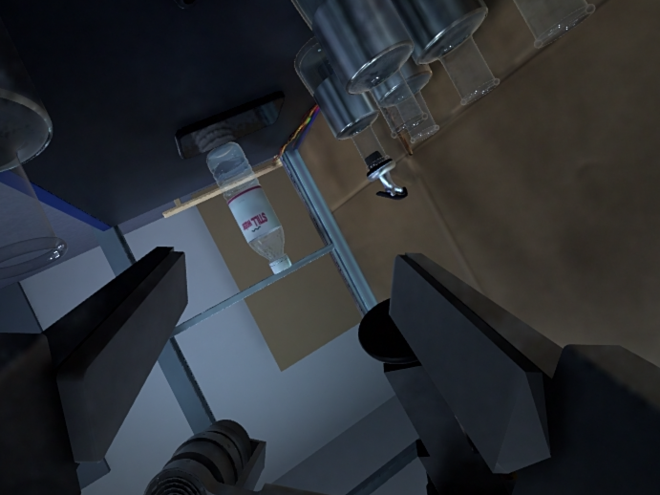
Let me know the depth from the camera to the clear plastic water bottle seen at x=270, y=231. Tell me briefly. Approximately 46.9 centimeters.
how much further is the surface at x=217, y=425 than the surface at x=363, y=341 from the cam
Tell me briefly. Approximately 27.3 centimeters.
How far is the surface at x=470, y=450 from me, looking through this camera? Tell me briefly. Roughly 12.5 centimeters.
